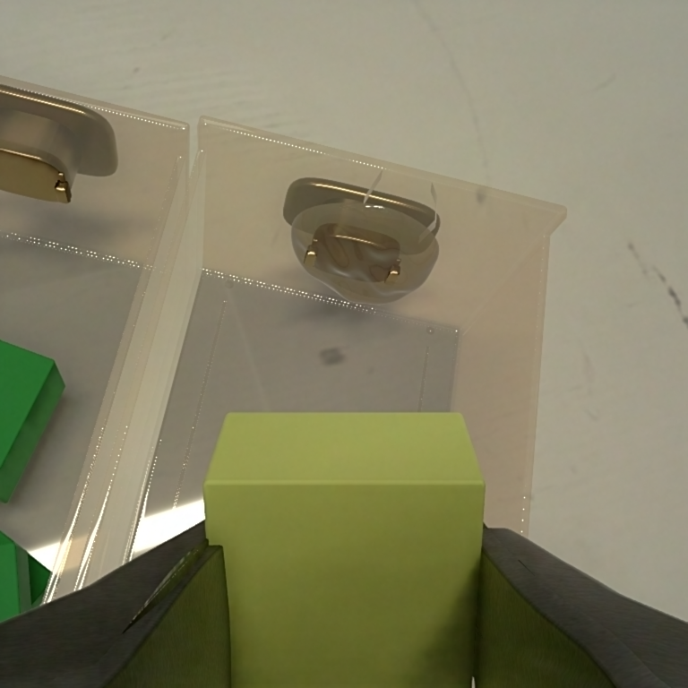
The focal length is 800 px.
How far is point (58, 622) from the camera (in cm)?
6.1
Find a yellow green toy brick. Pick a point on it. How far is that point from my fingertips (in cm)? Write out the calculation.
Where the fingertips would meet: pixel (343, 519), depth ≈ 10.4 cm
Yellow green toy brick: pixel (368, 537), depth ≈ 9.2 cm
Ahead = object depth - fingertip depth = 9.2 - 10.4 = -1.2 cm
Right of the fingertips ≈ 0.3 cm
Down from the fingertips ≈ 0.0 cm
Distance = √(ahead² + right² + down²) = √((-1.2)² + 0.3² + 0.0²) = 1.2 cm
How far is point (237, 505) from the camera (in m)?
0.09
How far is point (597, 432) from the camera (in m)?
0.23
